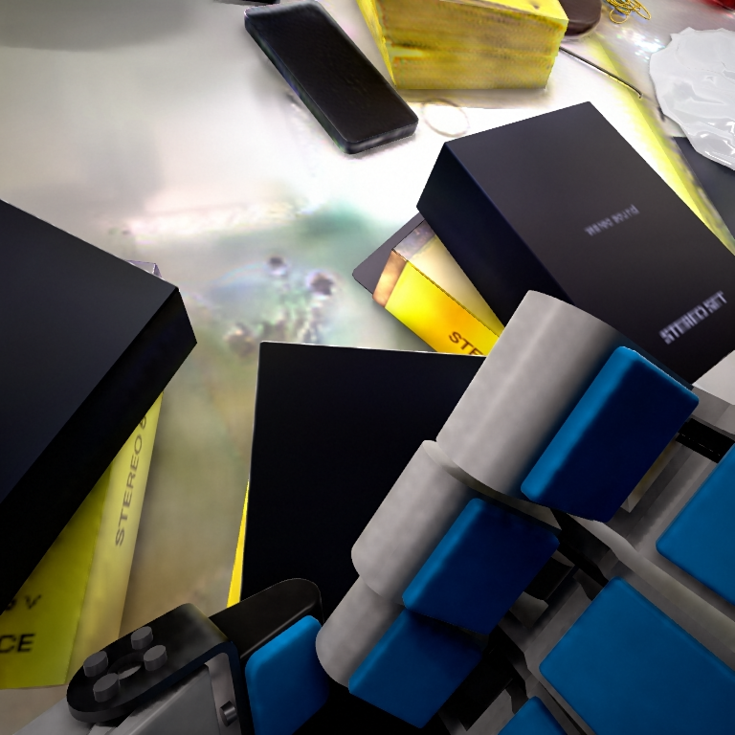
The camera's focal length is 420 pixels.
Q1. Where along the depth axis is the black phone located at (362, 90), counting from the camera? (Unit: metres)
A1. Maybe 0.369 m.

Q2. camera to pixel (339, 478) distance pls
(Unit: metres)
A2. The camera is 0.143 m from pixel (339, 478).

Q3. How far does pixel (152, 451) lie from the point of view of this shot? (Unit: metres)
A3. Close to 0.232 m.

Q4. Which has the larger depth value, pixel (357, 600) or pixel (672, 683)?
A4. Pixel (357, 600) is the farther one.

Q5. Quick one: depth of pixel (358, 409)? (Unit: metres)
A5. I'd say 0.154 m.

Q6. I need to know: is pixel (434, 231) over 0.5 m from the camera? Answer yes or no.
A6. No.

Q7. If I'm looking through this camera, how far away is pixel (506, 542)? (Unit: metres)
A7. Depth: 0.067 m.

